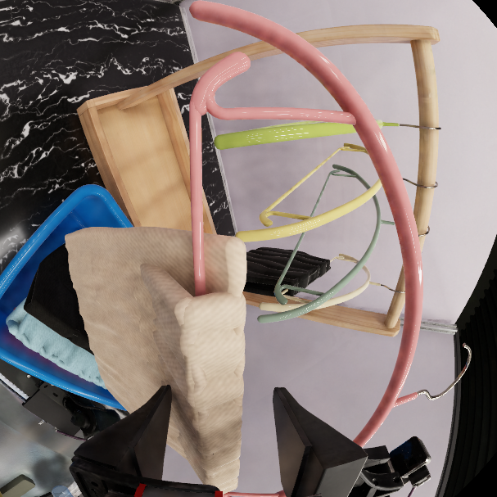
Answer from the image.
The lime green hanger near [255, 139] has a depth from the camera of 153 mm.
The yellow hanger near [295, 229] has a depth from the camera of 215 mm.
The cream hanger near [336, 300] has a depth from the camera of 317 mm.
